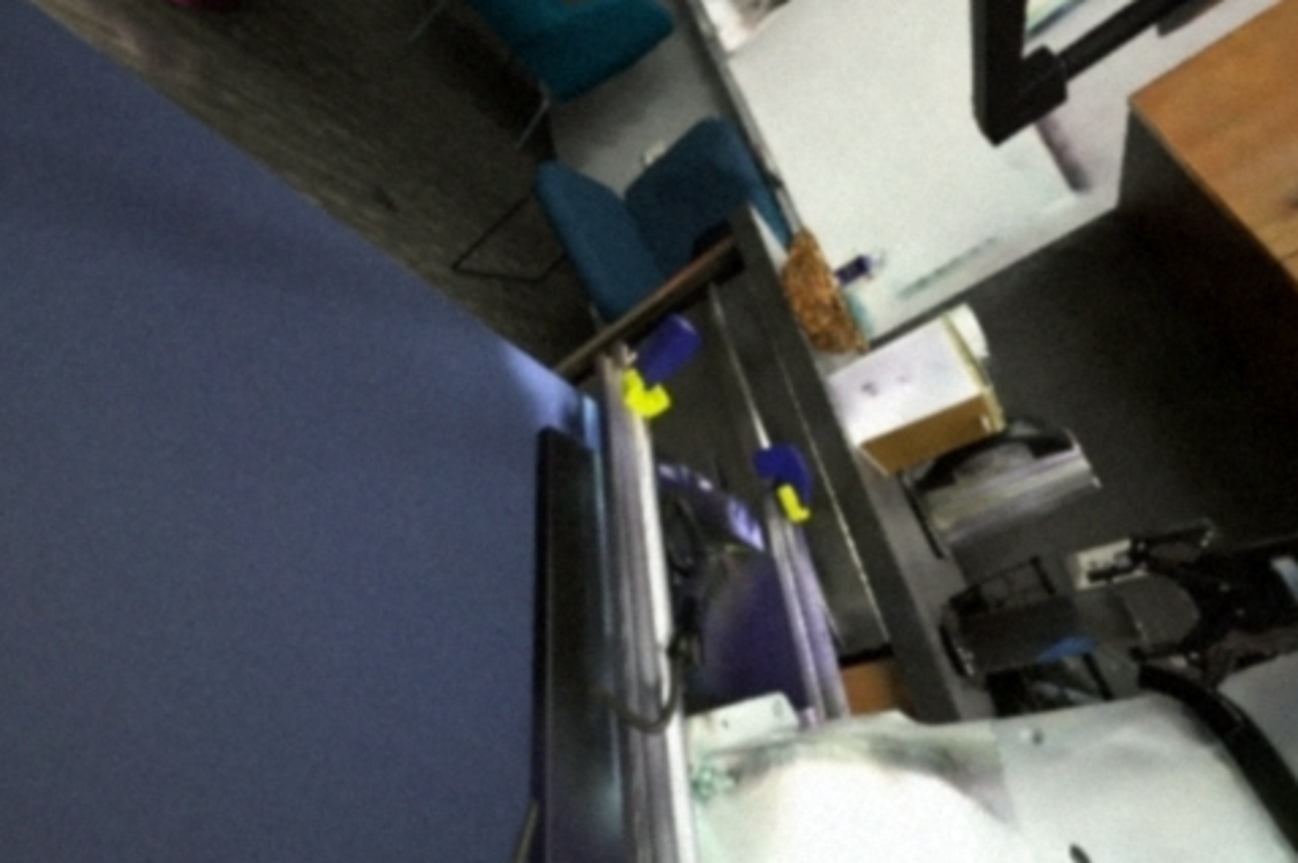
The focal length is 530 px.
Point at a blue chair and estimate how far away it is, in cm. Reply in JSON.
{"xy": [677, 188], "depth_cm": 161.9}
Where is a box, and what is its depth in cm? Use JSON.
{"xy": [900, 384], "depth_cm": 67.6}
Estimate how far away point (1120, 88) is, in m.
1.202
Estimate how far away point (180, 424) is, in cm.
18.0
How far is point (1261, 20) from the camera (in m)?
0.736
